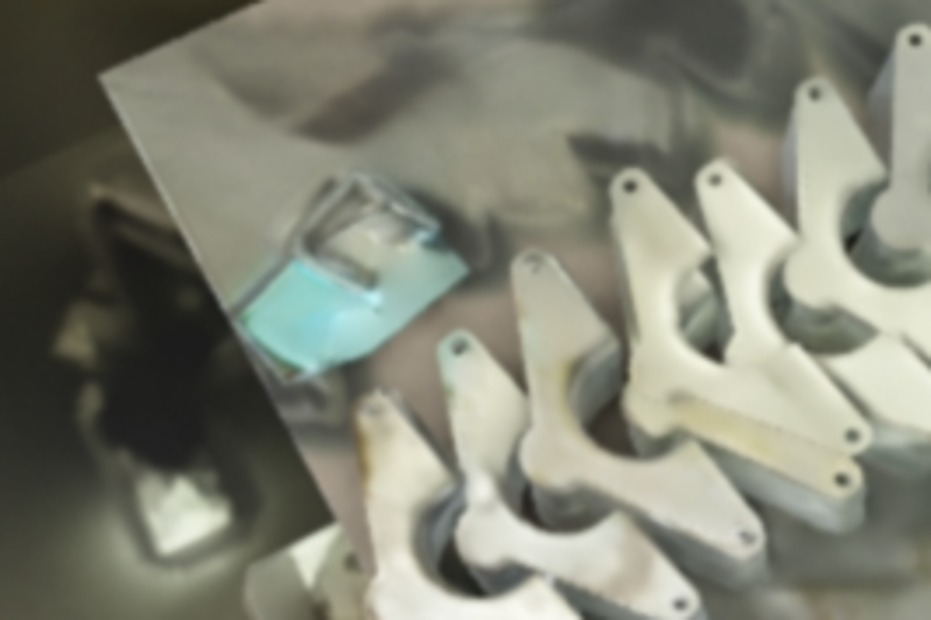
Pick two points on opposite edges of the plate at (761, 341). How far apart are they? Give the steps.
Physical size ≈ 10.2 cm
Edge pixels: (743, 182), (772, 360)
Size in pixels = √((772 − 743)² + (360 − 182)²) = 180 px
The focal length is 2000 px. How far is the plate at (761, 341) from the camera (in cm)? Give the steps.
Distance = focal length × physical size ÷ size in pixels = 2000 × 10.2 ÷ 180 = 113.3 cm
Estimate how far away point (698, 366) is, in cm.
105.2
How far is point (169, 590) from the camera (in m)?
1.918
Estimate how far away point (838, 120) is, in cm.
108.9
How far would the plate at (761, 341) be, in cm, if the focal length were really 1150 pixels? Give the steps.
Distance = focal length × physical size ÷ size in pixels = 1150 × 10.2 ÷ 180 = 65.2 cm
